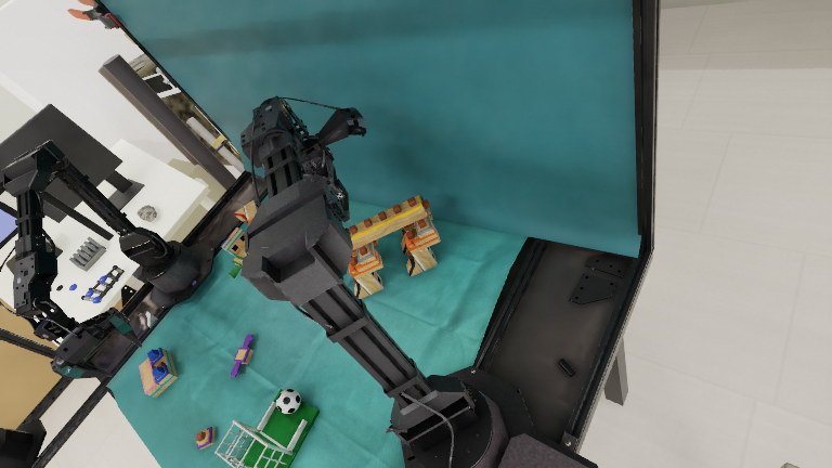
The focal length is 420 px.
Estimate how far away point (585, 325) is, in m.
0.69
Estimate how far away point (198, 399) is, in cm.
93.0
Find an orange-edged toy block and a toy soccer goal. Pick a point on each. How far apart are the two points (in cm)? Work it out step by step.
Orange-edged toy block: at (413, 242), depth ~ 82.2 cm
Toy soccer goal: at (287, 433), depth ~ 78.5 cm
Difference across the image ~ 42.3 cm
Depth difference = 82.2 - 78.5 = 3.7 cm
Distance = sqrt(difference across the image**2 + depth difference**2) = sqrt(42.3**2 + 3.7**2) = 42.5 cm
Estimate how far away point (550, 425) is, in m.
0.63
